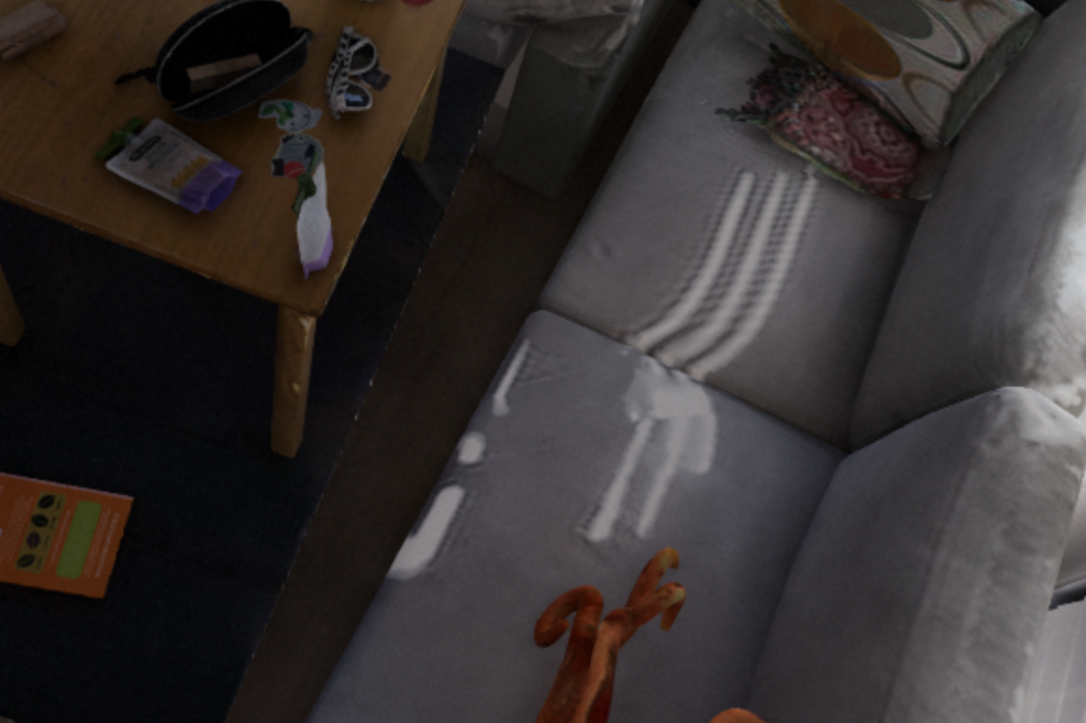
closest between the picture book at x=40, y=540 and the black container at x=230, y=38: The black container
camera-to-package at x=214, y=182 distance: 44.4 inches
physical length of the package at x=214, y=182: 4.5 inches
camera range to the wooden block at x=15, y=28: 45.4 inches
